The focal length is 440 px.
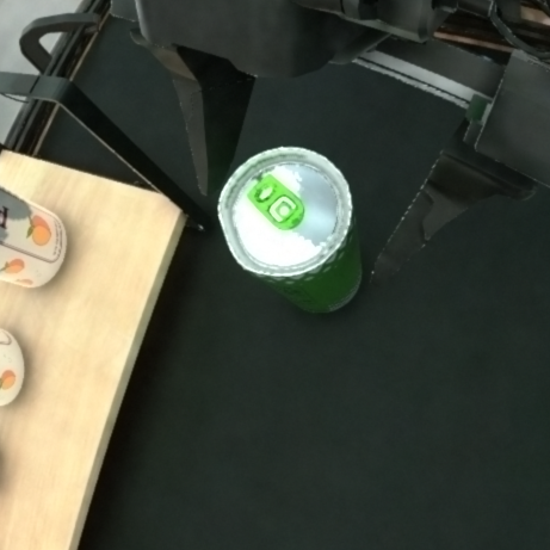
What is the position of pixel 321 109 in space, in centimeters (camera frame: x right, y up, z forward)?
(3.6, 12.5, 31.8)

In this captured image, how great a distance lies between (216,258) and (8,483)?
0.776ft

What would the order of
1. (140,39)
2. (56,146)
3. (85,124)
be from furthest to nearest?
(56,146) → (85,124) → (140,39)

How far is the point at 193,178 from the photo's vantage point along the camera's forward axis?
32.9cm

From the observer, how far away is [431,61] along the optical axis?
11.8 centimetres

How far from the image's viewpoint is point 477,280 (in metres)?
0.272

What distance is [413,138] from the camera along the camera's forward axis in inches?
11.75

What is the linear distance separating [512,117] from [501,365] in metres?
0.211

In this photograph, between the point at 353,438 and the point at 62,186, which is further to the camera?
the point at 62,186

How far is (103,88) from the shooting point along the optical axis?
0.369 meters

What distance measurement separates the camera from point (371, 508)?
0.260 m

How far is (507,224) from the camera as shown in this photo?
0.898 ft

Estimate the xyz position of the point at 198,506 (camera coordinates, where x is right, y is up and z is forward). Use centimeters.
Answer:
(-5.2, -16.4, 28.3)

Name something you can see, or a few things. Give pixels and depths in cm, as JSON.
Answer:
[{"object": "green can", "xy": [292, 197], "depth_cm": 16.8}]

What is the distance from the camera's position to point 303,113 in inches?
12.60

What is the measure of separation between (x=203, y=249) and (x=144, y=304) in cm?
6.7

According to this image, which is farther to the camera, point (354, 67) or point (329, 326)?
point (354, 67)

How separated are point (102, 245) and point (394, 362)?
207 mm
